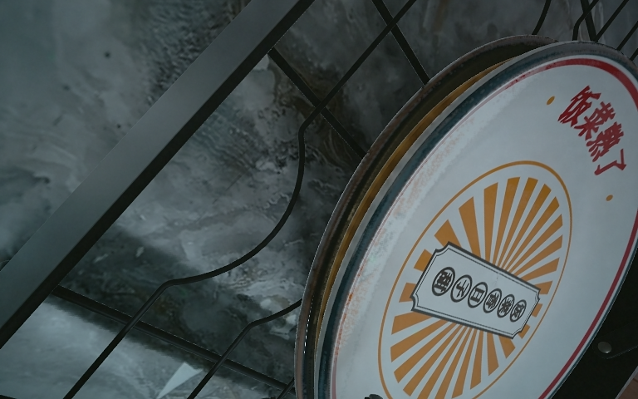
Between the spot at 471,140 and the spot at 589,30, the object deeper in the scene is the spot at 589,30.
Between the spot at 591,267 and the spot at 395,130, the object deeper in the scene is the spot at 591,267.
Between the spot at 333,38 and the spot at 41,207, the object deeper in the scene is the spot at 333,38.
